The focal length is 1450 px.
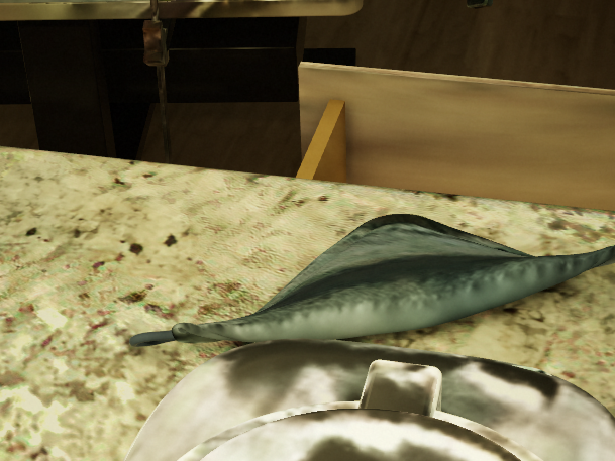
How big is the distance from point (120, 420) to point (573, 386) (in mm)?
275

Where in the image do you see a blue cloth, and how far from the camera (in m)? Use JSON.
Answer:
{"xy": [412, 259], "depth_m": 0.839}

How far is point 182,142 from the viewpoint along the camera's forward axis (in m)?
2.71

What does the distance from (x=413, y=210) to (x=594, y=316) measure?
0.480ft

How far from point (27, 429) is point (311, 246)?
0.22 meters

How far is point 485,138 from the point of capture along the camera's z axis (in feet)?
3.87

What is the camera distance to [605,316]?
82.6 centimetres

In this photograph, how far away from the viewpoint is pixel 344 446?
0.51m

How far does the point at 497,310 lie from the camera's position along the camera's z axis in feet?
2.73

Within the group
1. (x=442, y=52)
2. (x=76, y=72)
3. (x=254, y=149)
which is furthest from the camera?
(x=442, y=52)

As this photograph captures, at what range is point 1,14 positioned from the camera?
147.6 centimetres

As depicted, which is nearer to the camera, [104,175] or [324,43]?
[104,175]

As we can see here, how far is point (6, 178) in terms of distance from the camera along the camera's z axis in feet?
3.16

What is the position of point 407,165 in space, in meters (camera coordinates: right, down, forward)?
(0.084, -0.054, 1.214)

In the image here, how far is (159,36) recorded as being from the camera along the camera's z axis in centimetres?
144.6

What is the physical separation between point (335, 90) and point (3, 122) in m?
1.72

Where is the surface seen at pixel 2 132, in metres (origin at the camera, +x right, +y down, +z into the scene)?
(-0.580, -0.186, 2.762)

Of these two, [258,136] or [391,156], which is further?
[258,136]
